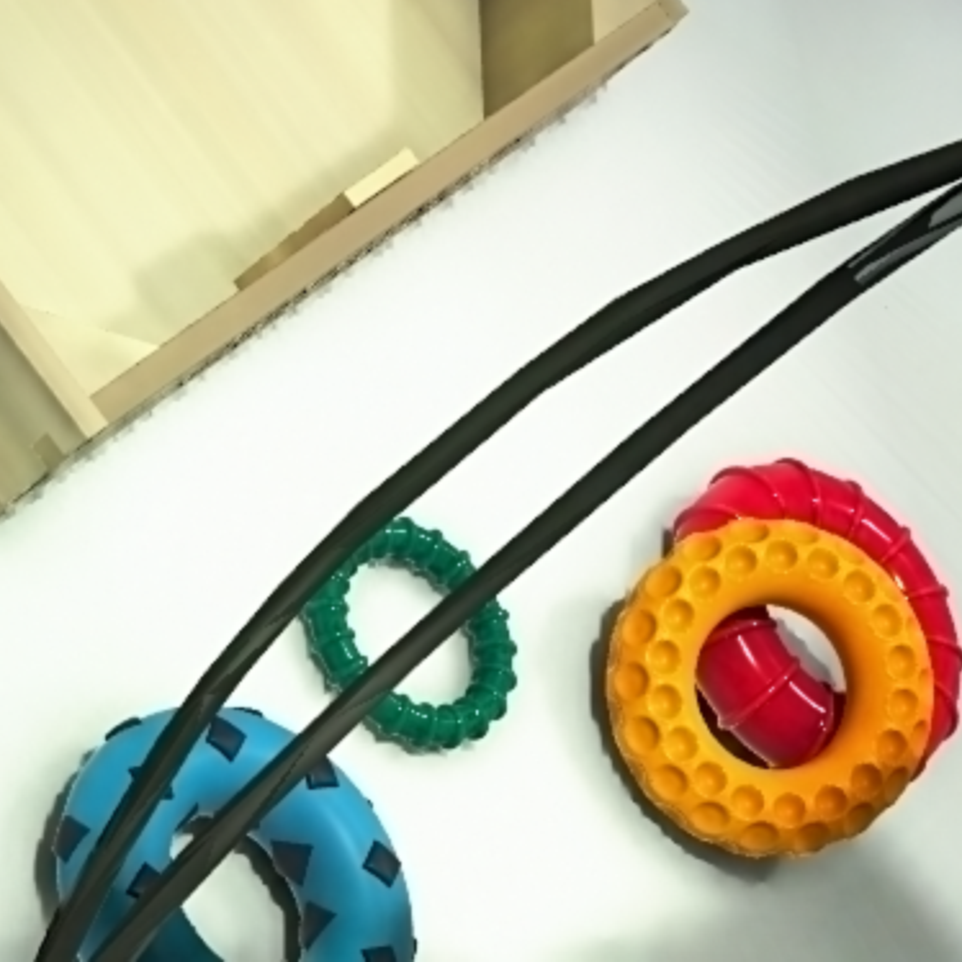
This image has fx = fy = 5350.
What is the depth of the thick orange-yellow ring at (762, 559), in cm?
139.4
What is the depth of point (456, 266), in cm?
143.7
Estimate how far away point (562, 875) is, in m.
1.357
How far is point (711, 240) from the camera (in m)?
1.504
